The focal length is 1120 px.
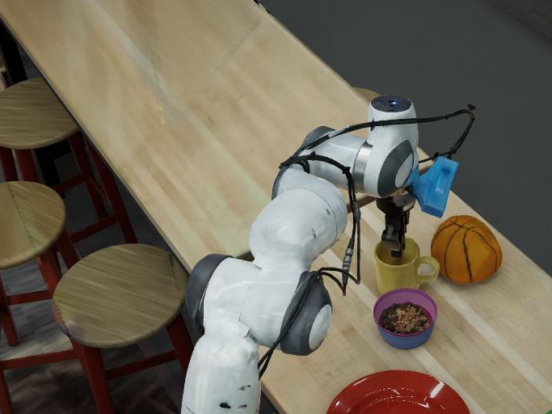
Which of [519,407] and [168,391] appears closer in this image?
[519,407]

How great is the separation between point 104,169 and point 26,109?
29.4 cm

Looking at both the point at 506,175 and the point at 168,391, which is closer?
the point at 168,391

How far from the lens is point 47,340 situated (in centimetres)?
347.8

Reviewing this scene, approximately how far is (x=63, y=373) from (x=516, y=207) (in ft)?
5.14

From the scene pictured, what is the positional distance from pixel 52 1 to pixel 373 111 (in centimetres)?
154.6

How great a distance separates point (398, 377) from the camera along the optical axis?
2.02 meters

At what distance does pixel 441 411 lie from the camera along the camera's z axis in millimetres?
1965

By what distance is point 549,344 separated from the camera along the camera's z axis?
2064 millimetres

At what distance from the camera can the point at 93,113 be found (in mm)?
2740

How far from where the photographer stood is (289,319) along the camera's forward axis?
1.53 m

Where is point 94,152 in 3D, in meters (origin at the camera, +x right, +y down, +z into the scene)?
(-0.545, -0.164, 3.369)

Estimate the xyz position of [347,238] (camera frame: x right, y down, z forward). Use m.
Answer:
(0.149, 0.065, 2.331)

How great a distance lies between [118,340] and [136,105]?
57.7 cm

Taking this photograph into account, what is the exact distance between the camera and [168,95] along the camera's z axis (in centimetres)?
276.1

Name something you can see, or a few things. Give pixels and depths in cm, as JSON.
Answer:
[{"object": "orange plush basketball", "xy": [453, 244], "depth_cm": 214.6}, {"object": "stool", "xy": [22, 130], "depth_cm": 325.3}, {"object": "purple blue bowl", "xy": [406, 293], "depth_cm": 213.8}]

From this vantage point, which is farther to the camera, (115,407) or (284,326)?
(115,407)

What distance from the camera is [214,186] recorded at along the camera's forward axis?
2.50 m
